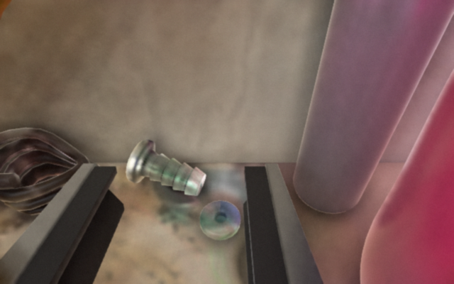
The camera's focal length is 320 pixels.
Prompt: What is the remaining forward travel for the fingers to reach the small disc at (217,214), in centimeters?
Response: Approx. 1.1 cm.

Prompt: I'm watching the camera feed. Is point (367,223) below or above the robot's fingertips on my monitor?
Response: In the camera image, point (367,223) is below the robot's fingertips.

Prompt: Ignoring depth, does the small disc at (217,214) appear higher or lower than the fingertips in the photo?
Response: In the photo, the small disc at (217,214) appears lower than the fingertips.

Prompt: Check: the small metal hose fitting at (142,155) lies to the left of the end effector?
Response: yep

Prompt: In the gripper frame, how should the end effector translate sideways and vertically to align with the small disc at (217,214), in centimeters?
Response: In the tool frame, pointing the fingers straight at the small disc at (217,214) calls for a shift of 1.3 cm right and 2.4 cm down.

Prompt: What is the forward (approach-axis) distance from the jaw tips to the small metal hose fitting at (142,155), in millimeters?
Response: Estimated 28 mm.

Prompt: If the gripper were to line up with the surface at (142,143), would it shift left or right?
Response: Easy: left.

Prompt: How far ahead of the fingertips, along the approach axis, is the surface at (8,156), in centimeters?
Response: 2.6 cm from the fingertips.

